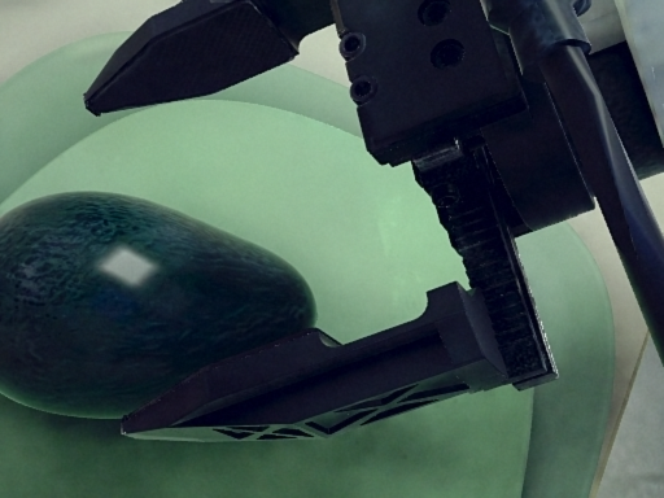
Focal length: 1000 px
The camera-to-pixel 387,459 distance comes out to 27 cm.
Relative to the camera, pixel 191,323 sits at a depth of 23 cm.
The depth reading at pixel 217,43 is 24 cm.
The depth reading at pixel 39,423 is 26 cm.
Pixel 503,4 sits 11 cm from the camera.
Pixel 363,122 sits 18 cm from the camera.
